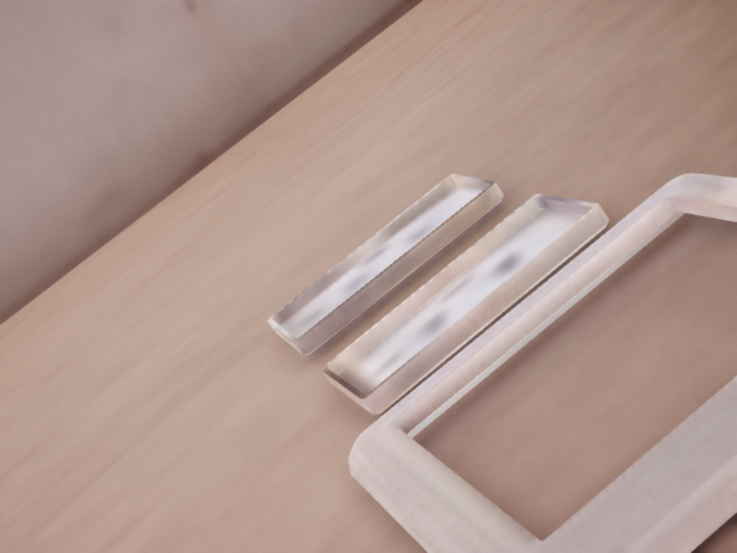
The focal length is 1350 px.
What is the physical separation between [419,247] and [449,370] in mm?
89

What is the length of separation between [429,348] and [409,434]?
2.5 cm

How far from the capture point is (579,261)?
0.807 ft

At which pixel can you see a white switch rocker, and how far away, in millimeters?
[387, 269], 325 millimeters

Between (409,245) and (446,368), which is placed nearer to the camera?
(446,368)

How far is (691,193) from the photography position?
0.24 metres

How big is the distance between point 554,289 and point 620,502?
7.5 cm

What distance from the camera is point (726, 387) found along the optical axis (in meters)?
0.18

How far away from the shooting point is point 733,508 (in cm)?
17.0

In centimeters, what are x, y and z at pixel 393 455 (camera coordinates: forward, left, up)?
(22.5, -0.4, -3.0)

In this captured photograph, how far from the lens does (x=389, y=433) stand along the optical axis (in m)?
0.23

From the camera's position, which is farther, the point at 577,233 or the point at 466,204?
the point at 466,204

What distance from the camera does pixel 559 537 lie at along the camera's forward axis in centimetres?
17.4

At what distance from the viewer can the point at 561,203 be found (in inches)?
11.48

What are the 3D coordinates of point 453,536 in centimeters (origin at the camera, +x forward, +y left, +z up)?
(19.2, -1.2, -3.7)

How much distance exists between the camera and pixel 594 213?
275 millimetres

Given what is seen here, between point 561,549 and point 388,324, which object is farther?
point 388,324

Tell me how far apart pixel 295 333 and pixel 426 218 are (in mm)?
46
